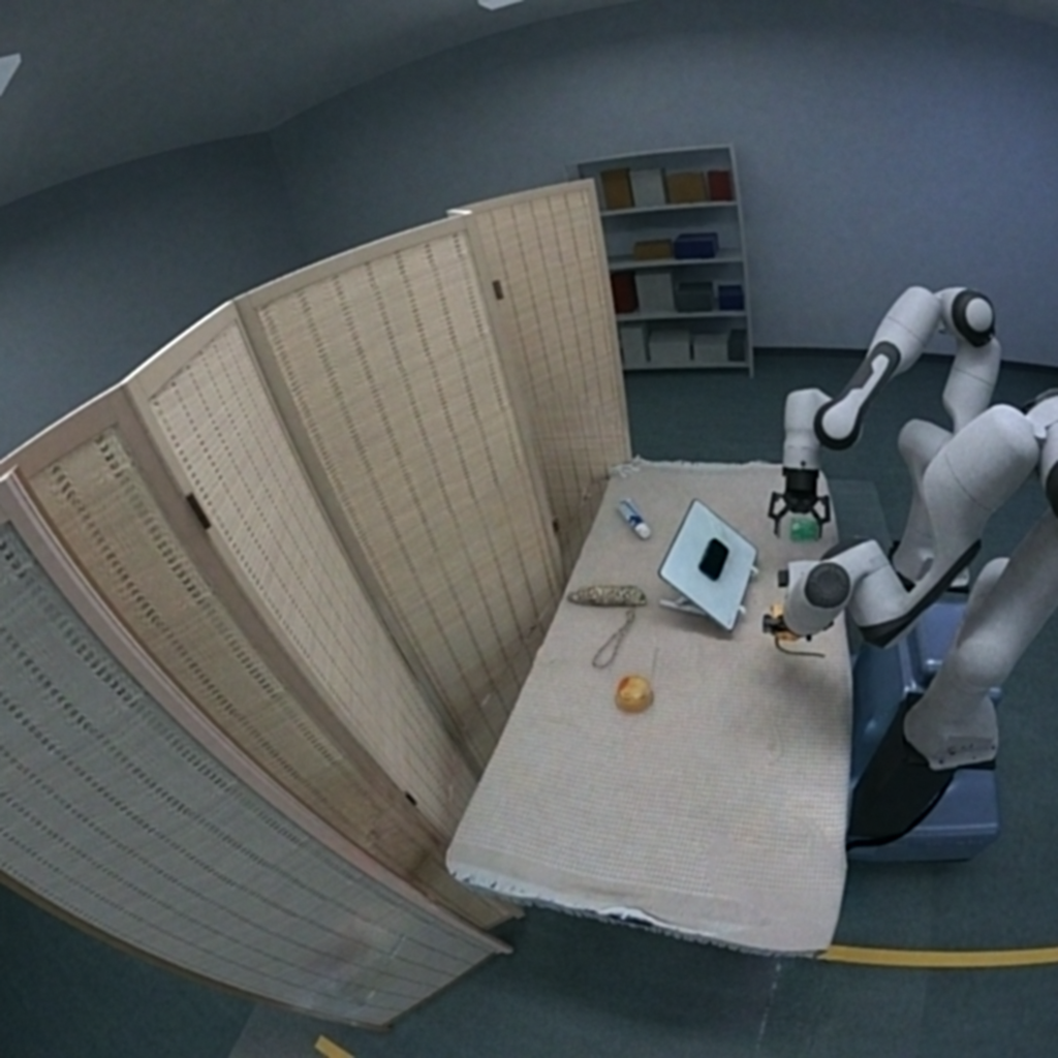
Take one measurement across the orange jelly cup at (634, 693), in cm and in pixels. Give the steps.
Real size ≈ 8.6 cm
Opposite edges: (629, 714), (640, 675)
Apparent size = √((640 - 629)² + (714 - 675)²) = 41 px
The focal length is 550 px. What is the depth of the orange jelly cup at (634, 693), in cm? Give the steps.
Distance from the camera = focal length · real size / apparent size = 550 · 8.6 / 41 = 115.4 cm
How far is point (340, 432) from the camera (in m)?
1.00
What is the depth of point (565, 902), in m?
0.79
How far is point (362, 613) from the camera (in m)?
1.07
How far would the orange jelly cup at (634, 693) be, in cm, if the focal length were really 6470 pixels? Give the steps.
Distance from the camera = focal length · real size / apparent size = 6470 · 8.6 / 41 = 1357.1 cm
